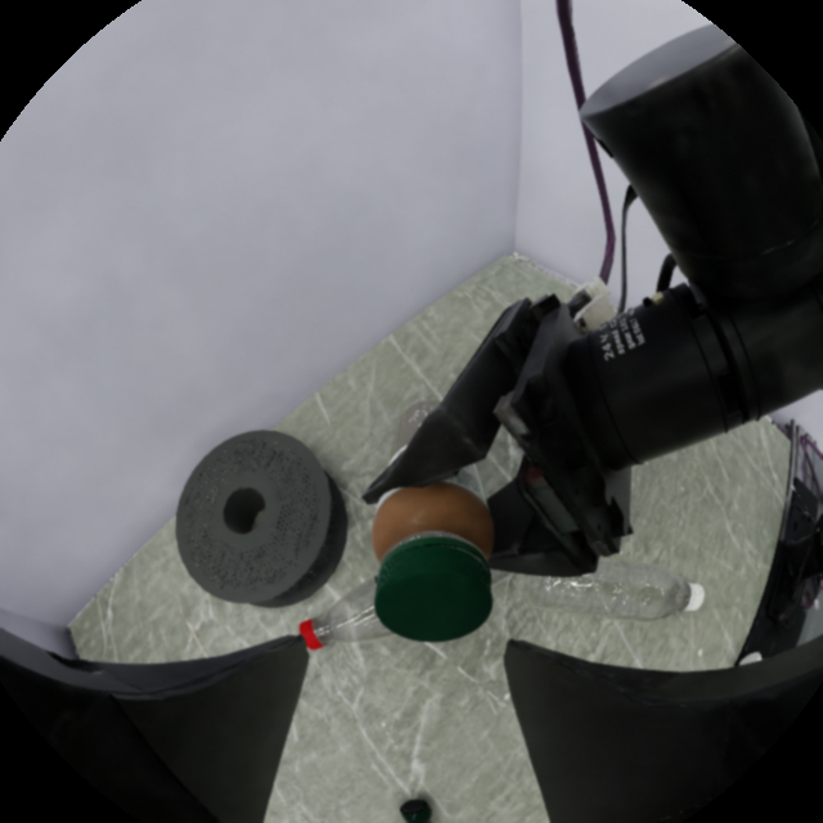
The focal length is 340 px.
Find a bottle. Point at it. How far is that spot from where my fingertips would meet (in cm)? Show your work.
Where the fingertips would meet: pixel (408, 640), depth ≈ 8.5 cm
Bottle: pixel (458, 500), depth ≈ 12.3 cm
Ahead = object depth - fingertip depth = 12.3 - 8.5 = 3.8 cm
Right of the fingertips ≈ 1.8 cm
Down from the fingertips ≈ -3.4 cm
Distance = √(ahead² + right² + down²) = √(3.8² + 1.8² + (-3.4)²) = 5.4 cm
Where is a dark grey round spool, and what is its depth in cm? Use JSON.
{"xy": [282, 490], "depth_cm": 32.9}
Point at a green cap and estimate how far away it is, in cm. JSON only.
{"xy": [427, 590], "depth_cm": 9.4}
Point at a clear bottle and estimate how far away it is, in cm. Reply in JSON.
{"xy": [646, 599], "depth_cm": 23.1}
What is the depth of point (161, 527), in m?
0.394
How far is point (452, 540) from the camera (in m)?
0.105
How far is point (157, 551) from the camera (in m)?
0.359
